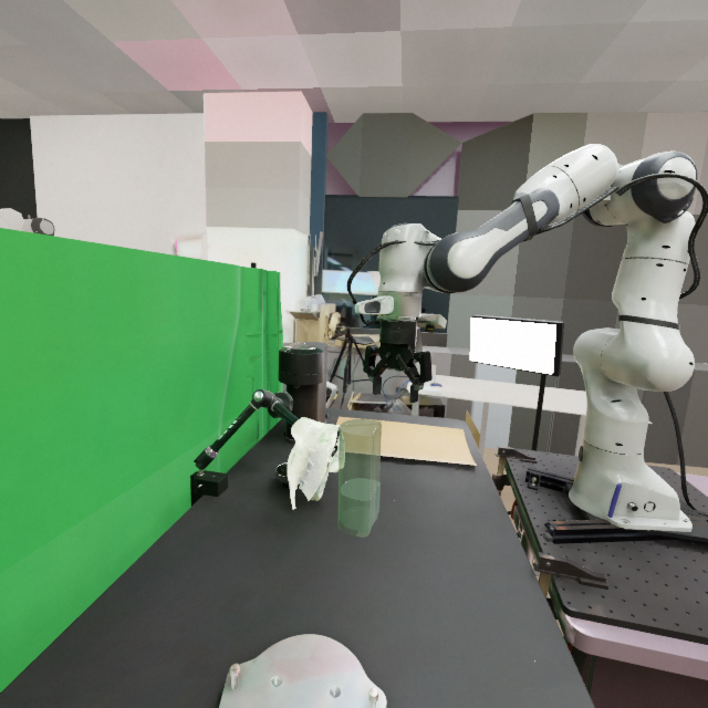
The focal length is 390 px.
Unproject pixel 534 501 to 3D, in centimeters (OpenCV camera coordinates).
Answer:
(42.8, 34.9, 92.1)

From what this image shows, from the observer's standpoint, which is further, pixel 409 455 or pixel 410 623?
pixel 409 455

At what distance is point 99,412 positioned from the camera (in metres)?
0.714

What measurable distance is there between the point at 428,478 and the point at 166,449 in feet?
2.157

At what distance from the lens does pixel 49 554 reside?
0.636 meters

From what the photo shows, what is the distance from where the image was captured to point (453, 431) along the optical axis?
1360 mm

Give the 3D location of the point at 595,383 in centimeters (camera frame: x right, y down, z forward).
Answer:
(52.2, 6.3, 84.1)

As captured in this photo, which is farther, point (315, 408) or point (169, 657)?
point (315, 408)

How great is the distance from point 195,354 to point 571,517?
3.187ft

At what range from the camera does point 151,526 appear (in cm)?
88.2

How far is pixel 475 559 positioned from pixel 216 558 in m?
0.471

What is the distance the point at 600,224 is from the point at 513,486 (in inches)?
26.48

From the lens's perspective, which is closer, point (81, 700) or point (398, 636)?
point (81, 700)

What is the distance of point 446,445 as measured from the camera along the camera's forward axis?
1263mm

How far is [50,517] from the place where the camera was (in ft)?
2.077

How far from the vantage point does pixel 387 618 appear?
58.1 cm

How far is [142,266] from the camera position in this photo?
0.794 meters
